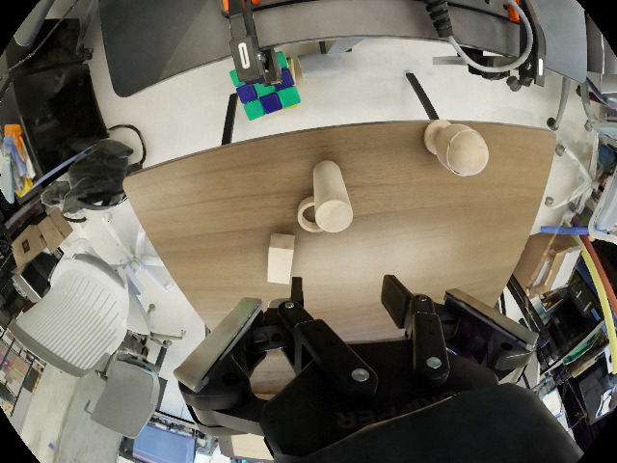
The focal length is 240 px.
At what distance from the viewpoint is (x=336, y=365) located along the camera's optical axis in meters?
0.067

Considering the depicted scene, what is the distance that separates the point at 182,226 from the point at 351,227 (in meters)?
0.223

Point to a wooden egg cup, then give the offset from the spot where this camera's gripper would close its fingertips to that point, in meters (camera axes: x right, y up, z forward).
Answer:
[440,139], offset (0.099, 0.124, 0.028)

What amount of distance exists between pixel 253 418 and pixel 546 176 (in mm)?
452

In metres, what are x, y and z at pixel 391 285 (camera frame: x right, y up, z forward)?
(0.053, -0.034, 0.146)

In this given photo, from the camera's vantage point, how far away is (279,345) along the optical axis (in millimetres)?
110

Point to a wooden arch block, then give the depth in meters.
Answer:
[279,242], 0.291 meters

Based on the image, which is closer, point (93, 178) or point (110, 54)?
point (110, 54)

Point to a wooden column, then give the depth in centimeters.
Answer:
(326, 186), 19.8 centimeters

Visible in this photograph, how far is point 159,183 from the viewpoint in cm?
26.2

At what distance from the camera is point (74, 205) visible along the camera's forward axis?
68.1 cm

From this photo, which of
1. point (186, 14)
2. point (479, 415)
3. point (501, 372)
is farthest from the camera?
point (186, 14)

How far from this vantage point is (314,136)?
0.236 m

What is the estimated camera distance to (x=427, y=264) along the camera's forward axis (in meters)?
0.342

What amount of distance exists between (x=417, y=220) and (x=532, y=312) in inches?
56.46

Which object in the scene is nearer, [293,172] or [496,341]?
[496,341]

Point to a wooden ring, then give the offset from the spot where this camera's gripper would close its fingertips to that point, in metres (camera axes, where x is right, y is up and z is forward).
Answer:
(306, 203), offset (-0.026, 0.069, 0.102)

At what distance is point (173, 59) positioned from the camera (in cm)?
16.2

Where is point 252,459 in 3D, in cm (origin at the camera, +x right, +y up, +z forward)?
(-14.7, -59.6, 42.8)

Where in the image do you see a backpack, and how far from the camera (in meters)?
(93, 189), 0.775 meters

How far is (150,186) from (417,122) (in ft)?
1.067

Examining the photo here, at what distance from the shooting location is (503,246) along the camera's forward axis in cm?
32.4
